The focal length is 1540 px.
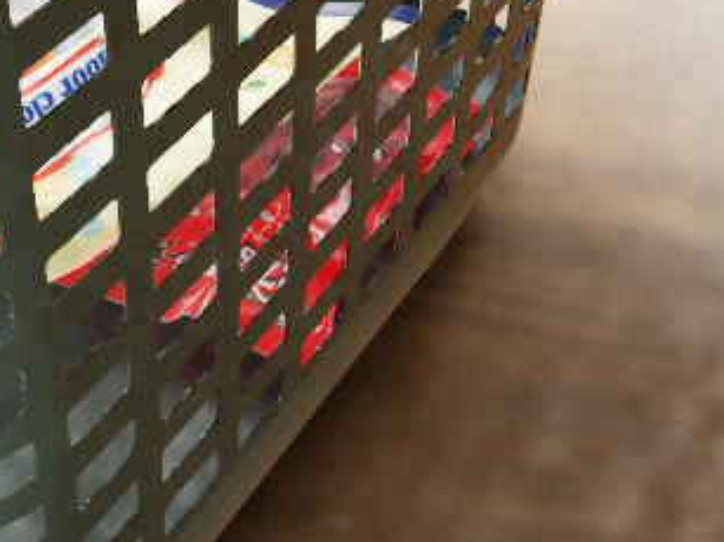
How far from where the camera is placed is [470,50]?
0.483 metres

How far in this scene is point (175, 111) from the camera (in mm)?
323

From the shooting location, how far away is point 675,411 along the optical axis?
1.661 ft

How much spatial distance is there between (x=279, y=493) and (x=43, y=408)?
6.72 inches

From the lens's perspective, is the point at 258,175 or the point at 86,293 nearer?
the point at 86,293

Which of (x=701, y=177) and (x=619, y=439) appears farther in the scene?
(x=701, y=177)

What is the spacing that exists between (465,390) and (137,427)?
17.5 centimetres

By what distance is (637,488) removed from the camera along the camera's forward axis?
481 millimetres

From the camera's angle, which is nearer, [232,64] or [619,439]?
[232,64]

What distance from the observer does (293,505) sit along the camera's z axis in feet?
1.566

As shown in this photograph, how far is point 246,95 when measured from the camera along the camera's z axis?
544mm

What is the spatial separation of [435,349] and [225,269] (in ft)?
0.553

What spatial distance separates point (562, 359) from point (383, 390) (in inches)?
2.44

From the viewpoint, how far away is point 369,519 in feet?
1.551

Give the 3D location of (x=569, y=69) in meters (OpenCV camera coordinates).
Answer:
(0.088, -0.086, 0.664)

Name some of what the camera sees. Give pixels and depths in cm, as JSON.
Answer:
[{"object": "grey plastic basket", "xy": [31, 439], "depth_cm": 32.3}]

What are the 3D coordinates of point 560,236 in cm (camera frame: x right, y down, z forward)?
(7.3, -1.3, 57.6)

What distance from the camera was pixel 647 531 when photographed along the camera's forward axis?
0.468 m
